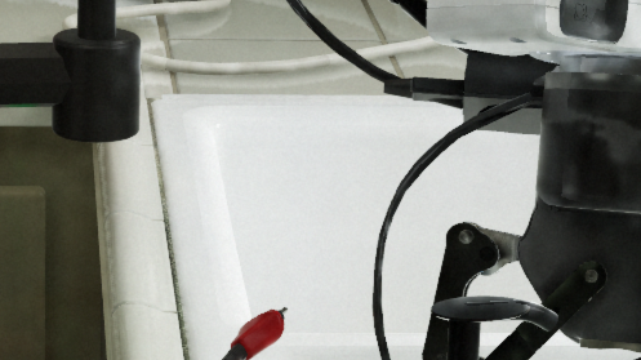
6ft — is the surface at x=539, y=265 closer than that to the camera? Reply YES or NO.
YES

3ft — is the surface at x=62, y=1 closer than that to the camera? Reply YES or NO.
NO

3ft — is the surface at x=329, y=185 closer than that to the camera? Reply YES or NO.
NO

2.3ft — is the surface at x=258, y=155 closer than that to the camera? Reply YES or NO.
NO

